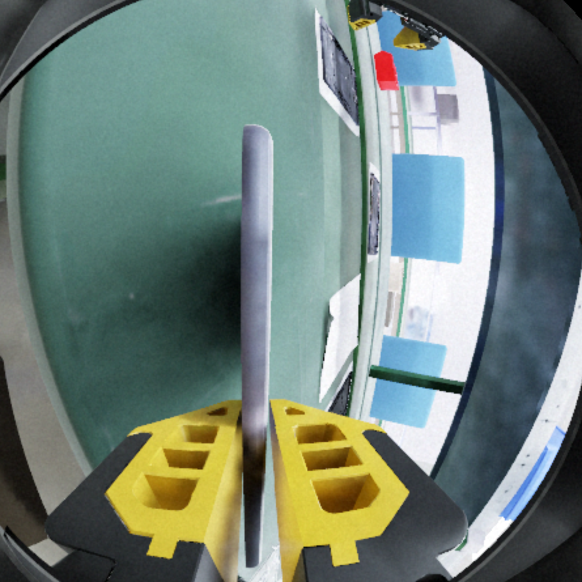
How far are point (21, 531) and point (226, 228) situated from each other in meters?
0.60

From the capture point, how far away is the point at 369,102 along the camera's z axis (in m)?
0.78

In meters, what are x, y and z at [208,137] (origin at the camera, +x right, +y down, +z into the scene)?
(-0.059, -0.117, 0.200)

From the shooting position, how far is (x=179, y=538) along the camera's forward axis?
0.03 m

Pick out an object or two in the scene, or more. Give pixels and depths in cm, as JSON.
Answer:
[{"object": "white paper sheet", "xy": [344, 325], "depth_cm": 65.5}, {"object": "grey tablet housing", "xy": [250, 293], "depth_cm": 6.1}, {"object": "red parts bin", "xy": [389, 67], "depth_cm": 86.0}]

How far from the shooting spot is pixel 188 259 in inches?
7.90

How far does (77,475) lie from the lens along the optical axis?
69.8 centimetres

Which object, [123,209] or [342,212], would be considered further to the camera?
[342,212]

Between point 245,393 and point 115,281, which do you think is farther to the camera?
point 115,281

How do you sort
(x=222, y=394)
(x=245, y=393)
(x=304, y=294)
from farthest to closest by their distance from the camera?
1. (x=304, y=294)
2. (x=222, y=394)
3. (x=245, y=393)

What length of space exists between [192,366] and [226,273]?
0.08 m

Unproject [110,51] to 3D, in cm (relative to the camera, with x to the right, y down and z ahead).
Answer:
(-9.8, -14.2, 11.1)

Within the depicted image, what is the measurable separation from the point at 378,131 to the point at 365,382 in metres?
0.96

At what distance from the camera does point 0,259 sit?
49.1cm

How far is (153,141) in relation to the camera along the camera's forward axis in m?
0.16

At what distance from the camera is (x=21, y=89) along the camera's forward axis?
3.21 inches

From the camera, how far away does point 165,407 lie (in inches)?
7.52

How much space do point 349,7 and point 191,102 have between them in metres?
0.32
